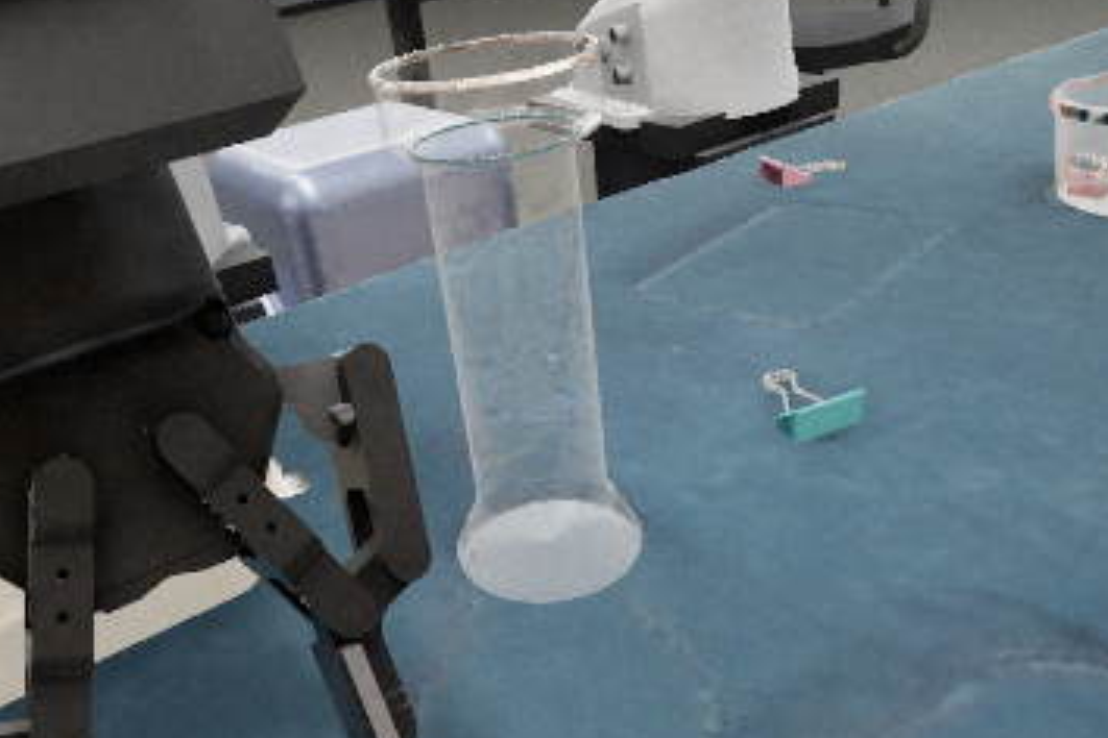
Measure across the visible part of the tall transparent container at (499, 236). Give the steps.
Actual span ≈ 17.6 cm
Edge pixels: (484, 37), (528, 599)
Span in pixels = √((528 - 484)² + (599 - 37)²) = 564 px
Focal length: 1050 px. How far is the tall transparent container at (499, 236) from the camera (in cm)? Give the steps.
Distance from the camera = focal length × actual span / span in pixels = 1050 × 17.6 / 564 = 32.8 cm
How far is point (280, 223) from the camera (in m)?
0.800
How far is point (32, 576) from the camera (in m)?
0.216
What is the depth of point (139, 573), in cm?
23.1
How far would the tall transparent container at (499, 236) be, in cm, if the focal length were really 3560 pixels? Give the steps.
Distance from the camera = focal length × actual span / span in pixels = 3560 × 17.6 / 564 = 111.1 cm
